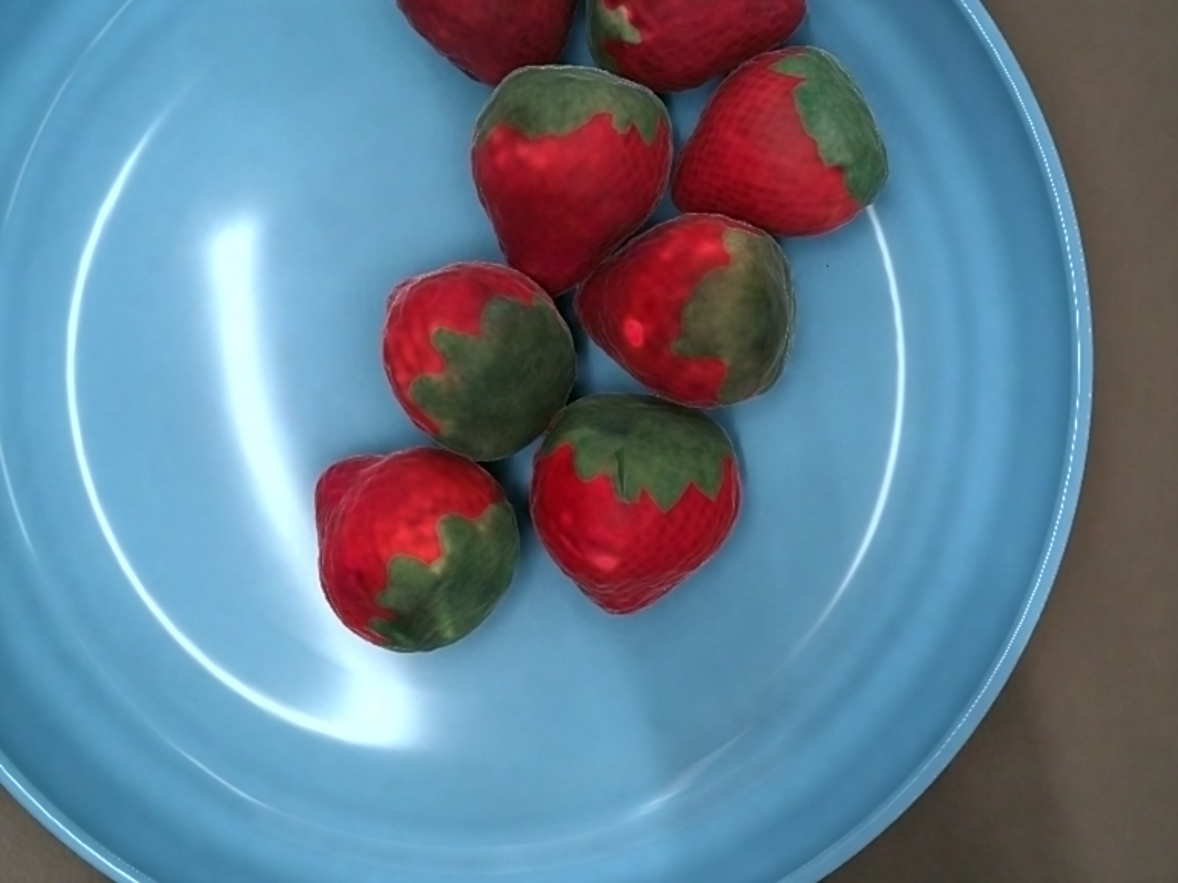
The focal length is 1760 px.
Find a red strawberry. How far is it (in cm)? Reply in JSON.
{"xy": [497, 350], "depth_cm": 26.6}
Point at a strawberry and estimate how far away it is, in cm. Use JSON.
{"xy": [718, 321], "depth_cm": 26.8}
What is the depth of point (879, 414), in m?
0.306
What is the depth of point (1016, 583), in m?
0.282
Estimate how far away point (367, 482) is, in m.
0.277
